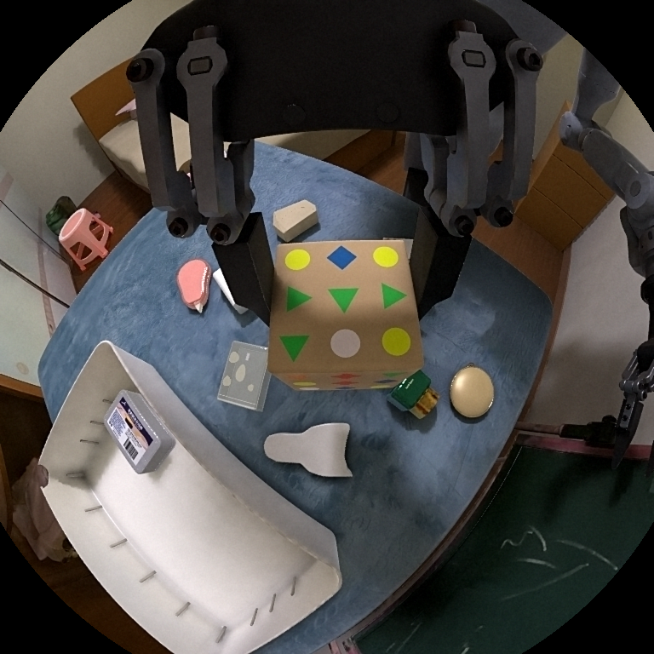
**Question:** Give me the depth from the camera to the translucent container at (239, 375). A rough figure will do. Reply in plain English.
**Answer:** Close to 0.25 m.

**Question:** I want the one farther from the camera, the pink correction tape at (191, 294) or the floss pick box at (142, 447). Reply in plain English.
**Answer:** My answer is the pink correction tape.

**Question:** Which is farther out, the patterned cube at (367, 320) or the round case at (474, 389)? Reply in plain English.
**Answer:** The round case is the farther one.

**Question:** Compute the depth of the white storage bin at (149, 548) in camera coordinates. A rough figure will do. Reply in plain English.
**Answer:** It's 0.20 m away.

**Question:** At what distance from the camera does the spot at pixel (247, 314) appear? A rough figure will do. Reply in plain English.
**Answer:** About 0.31 m.

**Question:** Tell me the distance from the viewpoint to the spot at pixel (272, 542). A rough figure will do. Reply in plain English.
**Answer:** Maybe 0.21 m.

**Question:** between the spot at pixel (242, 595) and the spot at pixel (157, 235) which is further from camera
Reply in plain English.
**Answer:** It's the spot at pixel (157, 235).

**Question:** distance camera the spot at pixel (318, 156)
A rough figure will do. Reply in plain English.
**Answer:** I'd say 1.02 m.

